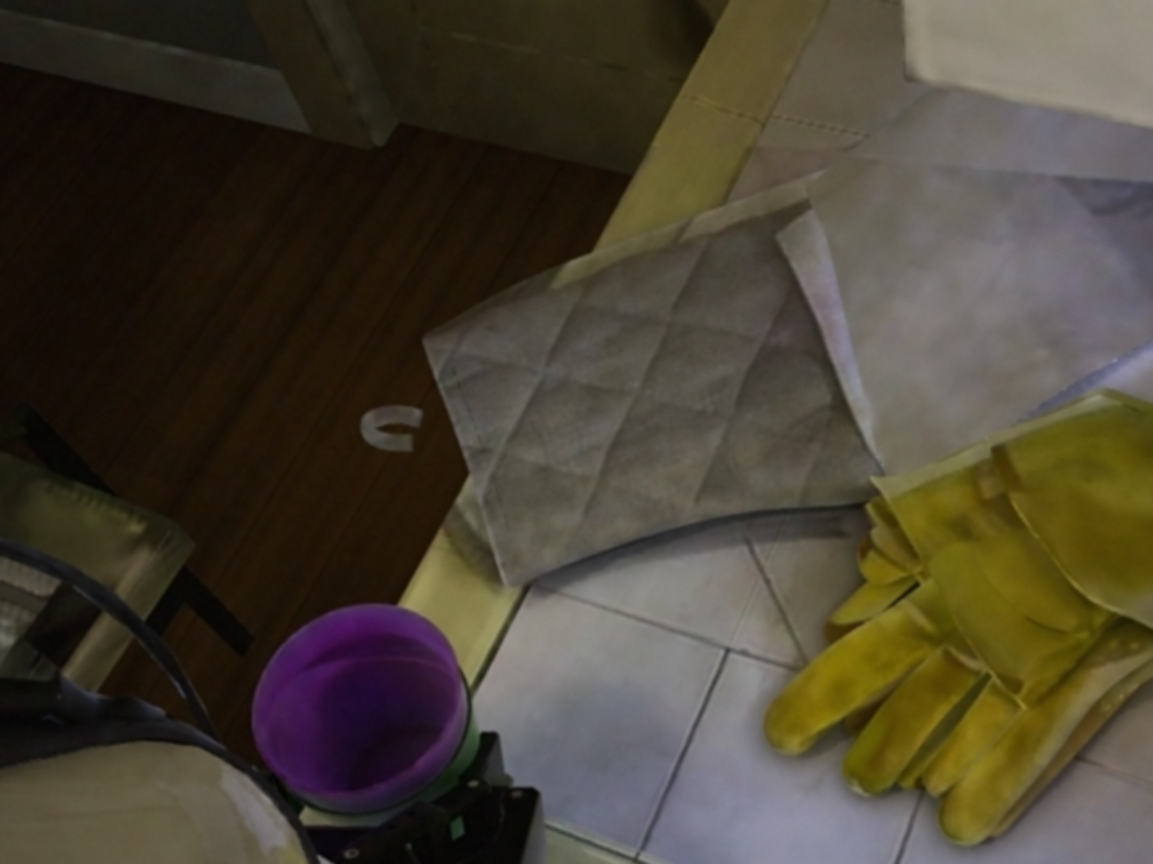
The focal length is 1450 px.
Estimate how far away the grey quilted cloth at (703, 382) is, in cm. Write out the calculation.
True size ≈ 20.6 cm
Opposite edges: (466, 462), (848, 334)
Apparent size = √((848 - 466)² + (462 - 334)²) = 403 px
Depth = focal length · true size / apparent size = 1450 · 20.6 / 403 = 74.1 cm
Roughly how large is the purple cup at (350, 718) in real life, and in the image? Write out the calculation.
True size ≈ 7.7 cm
Opposite edges: (287, 782), (440, 629)
Apparent size = √((440 - 287)² + (782 - 629)²) = 216 px
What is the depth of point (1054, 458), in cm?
66.5
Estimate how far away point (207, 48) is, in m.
2.169
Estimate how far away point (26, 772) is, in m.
0.253
